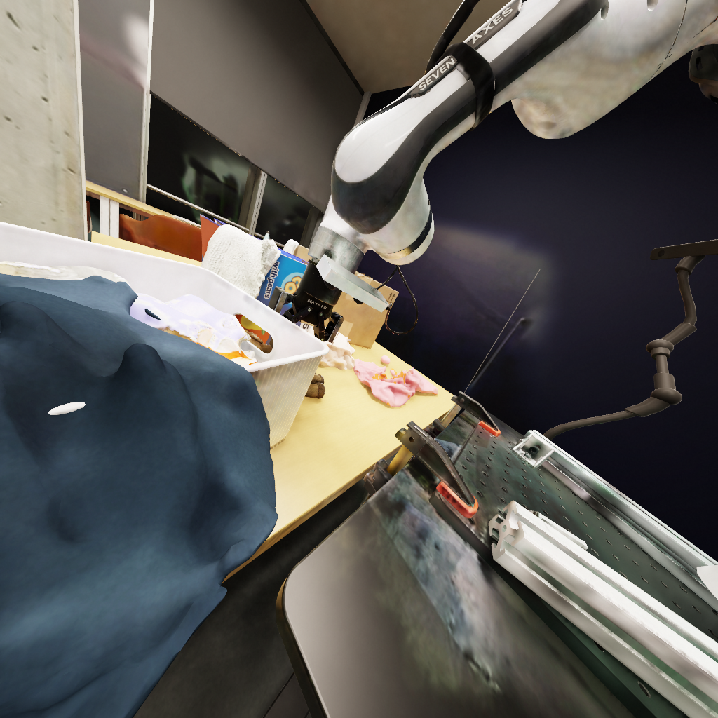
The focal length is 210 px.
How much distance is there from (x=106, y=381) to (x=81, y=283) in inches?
4.17

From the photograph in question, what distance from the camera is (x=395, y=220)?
9.47 inches

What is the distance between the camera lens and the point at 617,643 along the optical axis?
0.494ft

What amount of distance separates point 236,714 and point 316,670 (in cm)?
84.2

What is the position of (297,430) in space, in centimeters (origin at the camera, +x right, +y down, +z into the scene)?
(-10.1, 11.9, 34.6)

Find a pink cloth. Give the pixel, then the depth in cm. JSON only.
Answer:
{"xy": [394, 393], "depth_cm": 58.3}

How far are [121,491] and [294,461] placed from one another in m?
0.23

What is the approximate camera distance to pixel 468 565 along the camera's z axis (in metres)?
0.18

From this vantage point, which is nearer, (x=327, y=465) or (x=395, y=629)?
(x=395, y=629)

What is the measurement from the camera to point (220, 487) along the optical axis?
107 millimetres

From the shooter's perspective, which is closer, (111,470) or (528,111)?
(111,470)

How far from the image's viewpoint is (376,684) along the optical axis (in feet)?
0.36

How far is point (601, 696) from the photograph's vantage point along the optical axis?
14.3cm

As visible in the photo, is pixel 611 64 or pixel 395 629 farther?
pixel 611 64

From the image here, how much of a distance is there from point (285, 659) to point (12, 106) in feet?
3.97

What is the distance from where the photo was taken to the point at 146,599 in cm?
7.1

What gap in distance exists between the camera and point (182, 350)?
0.443ft

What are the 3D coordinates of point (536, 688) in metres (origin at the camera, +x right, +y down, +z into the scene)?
(0.113, 0.209, 0.133)
